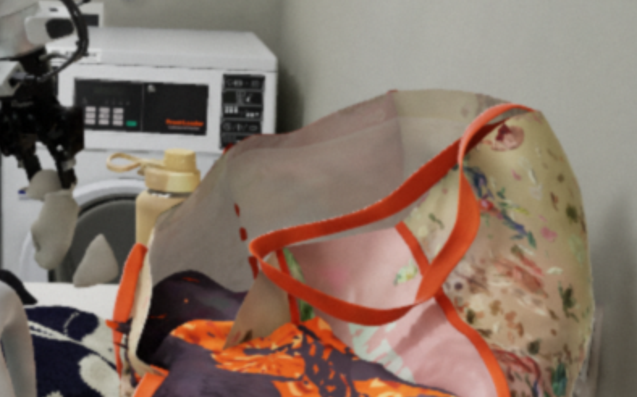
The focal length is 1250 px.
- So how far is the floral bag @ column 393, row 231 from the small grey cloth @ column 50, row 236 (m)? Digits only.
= 0.46
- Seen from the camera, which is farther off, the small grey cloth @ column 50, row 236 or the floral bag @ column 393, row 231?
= small grey cloth
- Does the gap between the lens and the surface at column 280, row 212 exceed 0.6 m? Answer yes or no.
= yes
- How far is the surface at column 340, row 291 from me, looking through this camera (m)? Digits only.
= 1.15
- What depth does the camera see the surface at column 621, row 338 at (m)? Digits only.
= 1.20
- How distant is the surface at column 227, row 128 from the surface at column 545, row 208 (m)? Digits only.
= 2.09
